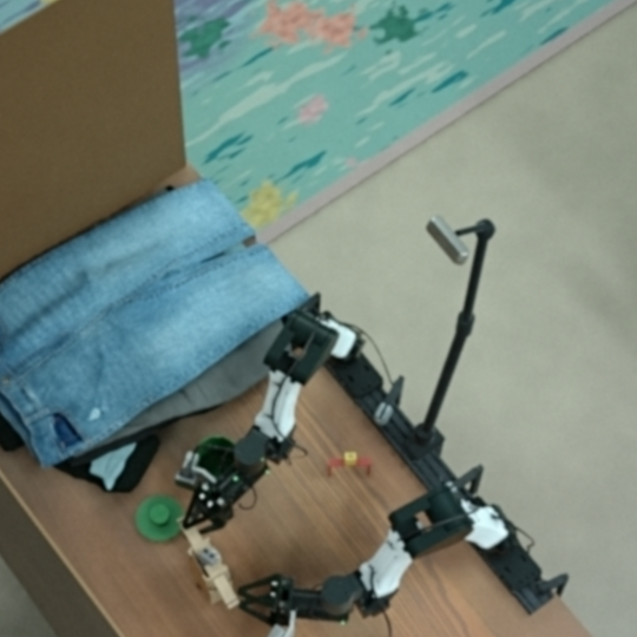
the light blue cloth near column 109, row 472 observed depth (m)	3.66
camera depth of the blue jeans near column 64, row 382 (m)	3.72
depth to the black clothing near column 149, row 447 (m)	3.70
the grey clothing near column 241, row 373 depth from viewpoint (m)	3.77
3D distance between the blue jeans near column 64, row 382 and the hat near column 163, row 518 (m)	0.35
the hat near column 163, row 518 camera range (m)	3.62
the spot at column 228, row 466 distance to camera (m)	3.69
